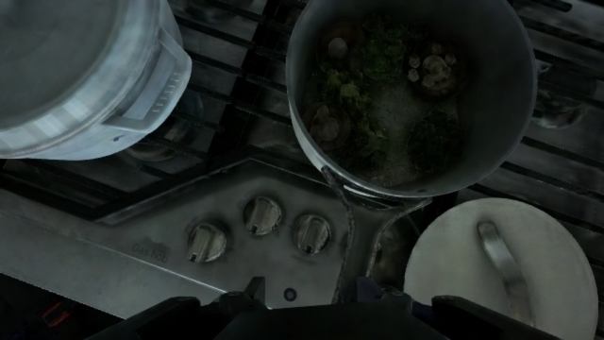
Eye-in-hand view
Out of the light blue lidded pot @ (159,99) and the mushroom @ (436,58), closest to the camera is the light blue lidded pot.
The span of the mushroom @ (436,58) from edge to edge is 0.062 meters.
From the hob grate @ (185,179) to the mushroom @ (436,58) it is 0.291 meters.
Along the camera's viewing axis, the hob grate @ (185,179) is 0.351 meters out.
